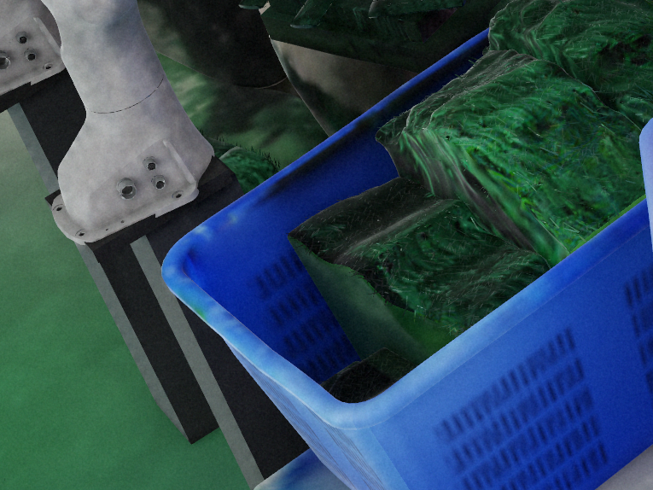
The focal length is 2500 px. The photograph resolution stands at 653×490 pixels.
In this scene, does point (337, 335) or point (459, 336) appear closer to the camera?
point (459, 336)

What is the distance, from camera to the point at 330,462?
123.45 inches

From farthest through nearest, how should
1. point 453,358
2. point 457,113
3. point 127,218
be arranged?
point 127,218, point 457,113, point 453,358

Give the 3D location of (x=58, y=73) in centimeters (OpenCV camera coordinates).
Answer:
(-38.1, -24.3, 355.9)

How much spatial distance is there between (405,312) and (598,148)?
296 mm

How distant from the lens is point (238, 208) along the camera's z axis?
3093 millimetres

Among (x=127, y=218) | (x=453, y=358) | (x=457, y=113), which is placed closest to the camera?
(x=453, y=358)

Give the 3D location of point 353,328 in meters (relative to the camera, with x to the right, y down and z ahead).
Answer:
(0.034, 0.105, 3.145)

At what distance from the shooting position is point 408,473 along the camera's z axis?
9.269ft

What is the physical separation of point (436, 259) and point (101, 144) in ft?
1.594

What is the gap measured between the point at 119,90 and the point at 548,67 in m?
0.543

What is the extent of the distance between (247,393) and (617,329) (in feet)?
2.151

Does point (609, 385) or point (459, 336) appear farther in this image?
point (609, 385)

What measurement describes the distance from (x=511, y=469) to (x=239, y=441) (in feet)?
2.128

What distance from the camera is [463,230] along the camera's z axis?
9.743ft

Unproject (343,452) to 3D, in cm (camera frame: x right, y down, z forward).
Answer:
(2.0, 24.7, 297.9)

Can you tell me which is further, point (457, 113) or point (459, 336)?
point (457, 113)

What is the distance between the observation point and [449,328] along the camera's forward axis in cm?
286.2

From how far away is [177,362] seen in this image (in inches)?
152.85

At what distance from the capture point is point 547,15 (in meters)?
3.030

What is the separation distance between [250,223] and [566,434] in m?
0.480

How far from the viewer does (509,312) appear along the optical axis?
2.763 meters

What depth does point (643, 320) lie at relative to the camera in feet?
9.624
